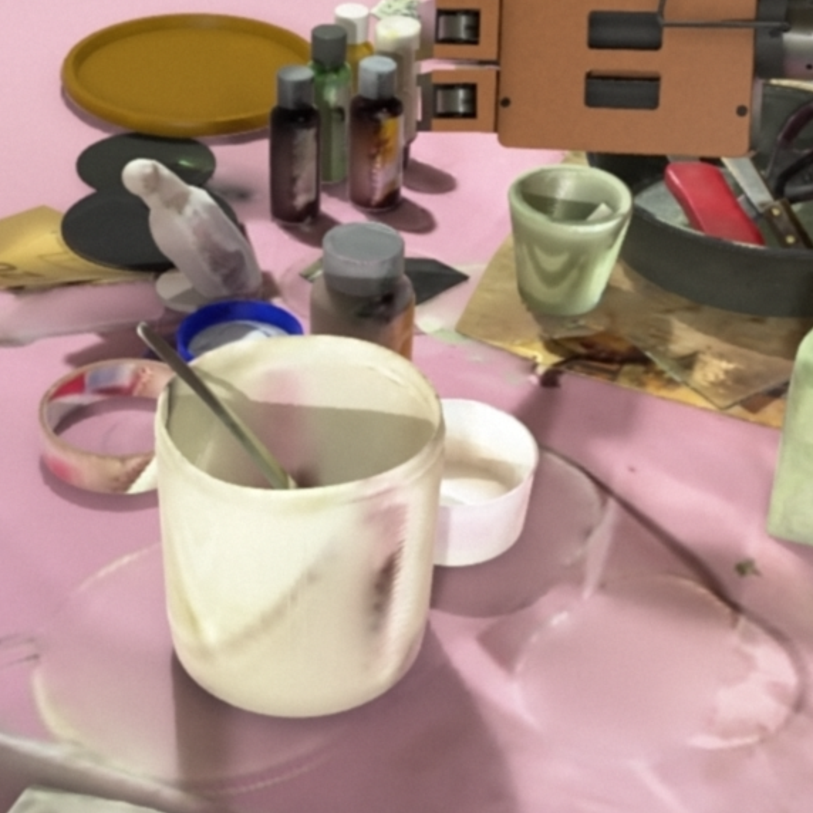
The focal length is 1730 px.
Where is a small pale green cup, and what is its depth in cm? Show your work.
Position in the image: (549, 195)
Opposite edges: (534, 308), (581, 166)
Size in the image = sqrt((581 - 534)**2 + (308 - 166)**2) = 150 px
Actual size ~ 9.3 cm
Depth = focal length * actual size / size in the image = 1730 * 9.3 / 150 = 107.3 cm
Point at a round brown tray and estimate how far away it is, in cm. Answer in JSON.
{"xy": [230, 95], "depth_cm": 127.9}
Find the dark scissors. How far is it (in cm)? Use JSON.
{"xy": [788, 165], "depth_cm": 114.8}
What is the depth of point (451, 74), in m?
0.852
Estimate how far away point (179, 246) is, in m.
1.009
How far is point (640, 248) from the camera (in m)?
1.078
